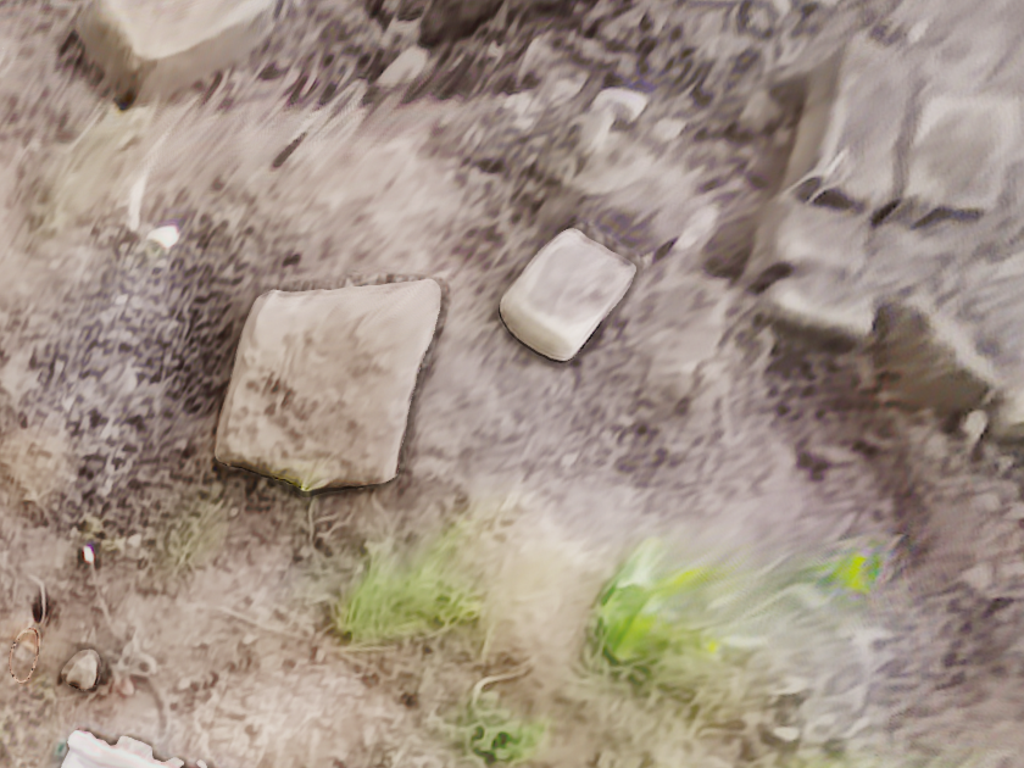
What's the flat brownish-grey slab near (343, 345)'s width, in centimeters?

21

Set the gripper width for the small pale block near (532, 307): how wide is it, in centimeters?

11

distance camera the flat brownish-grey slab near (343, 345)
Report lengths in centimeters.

139

